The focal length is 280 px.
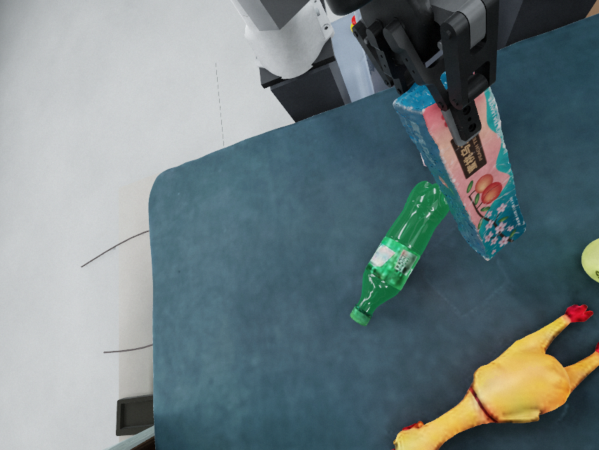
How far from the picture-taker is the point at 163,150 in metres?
1.81

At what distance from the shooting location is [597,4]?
70.3 centimetres

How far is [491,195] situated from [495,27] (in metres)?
0.17

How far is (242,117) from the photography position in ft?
5.30

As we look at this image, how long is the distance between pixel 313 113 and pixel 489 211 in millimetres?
561

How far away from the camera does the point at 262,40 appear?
0.54m

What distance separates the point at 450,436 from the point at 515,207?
12.47 inches

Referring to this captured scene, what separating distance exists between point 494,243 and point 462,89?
0.21m

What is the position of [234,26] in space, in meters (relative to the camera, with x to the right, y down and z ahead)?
(-0.403, -1.239, 1.771)

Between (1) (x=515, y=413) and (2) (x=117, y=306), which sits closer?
(1) (x=515, y=413)

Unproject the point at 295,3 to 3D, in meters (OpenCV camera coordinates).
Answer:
(-0.002, -0.104, 0.132)

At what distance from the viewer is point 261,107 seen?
1577 millimetres

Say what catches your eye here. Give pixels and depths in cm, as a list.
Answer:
- yellow rubber chicken (543,390): 31.5 cm
- green plastic bottle (383,285): 41.0 cm

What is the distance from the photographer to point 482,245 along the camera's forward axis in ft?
0.97

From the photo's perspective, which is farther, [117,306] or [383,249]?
[117,306]

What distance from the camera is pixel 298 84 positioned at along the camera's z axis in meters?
0.63

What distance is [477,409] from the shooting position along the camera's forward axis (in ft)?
1.15
